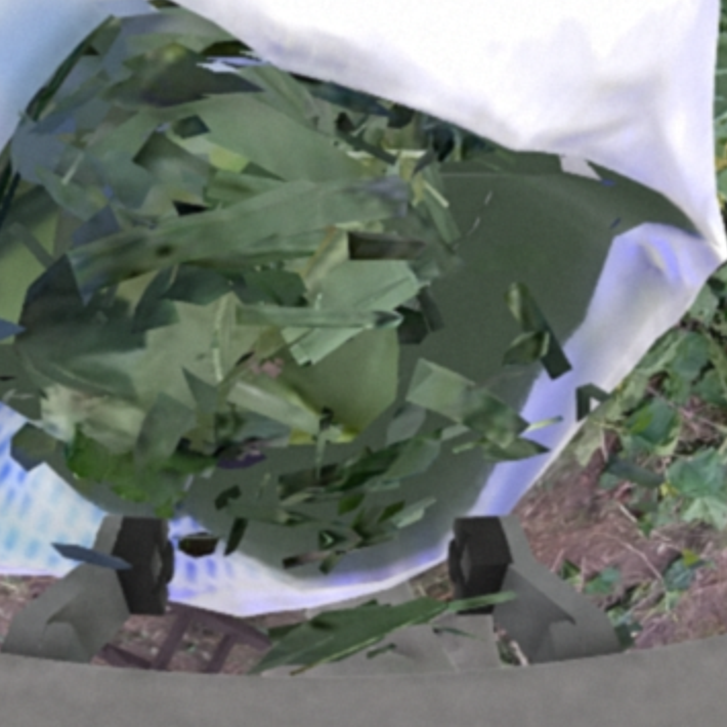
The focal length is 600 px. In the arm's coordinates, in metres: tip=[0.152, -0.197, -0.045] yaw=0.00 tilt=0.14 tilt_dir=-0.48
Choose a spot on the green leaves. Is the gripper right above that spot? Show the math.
Green leaves: pixel (119, 160)
Where the gripper would land: (293, 423)
Offset right in the image ≈ -0.042 m
Offset up in the image ≈ 0.074 m
Image right, in the arm's axes = (cos(yaw), sin(yaw)) = (cos(0.00), sin(0.00)) = (1.000, 0.000)
Image up, in the arm's axes = (-sin(yaw), cos(yaw)) = (0.000, 1.000)
Move = offset right × image right + offset up × image up = -0.042 × (1.000, 0.000) + 0.074 × (0.000, 1.000) = (-0.042, 0.074) m
Goal = tip + move = (0.152, -0.197) + (-0.042, 0.074) = (0.110, -0.123) m
Distance to move = √((-0.042)² + 0.074²) = 0.085 m
Lined up (within 0.02 m)? 0.085 ≥ 0.02, so no
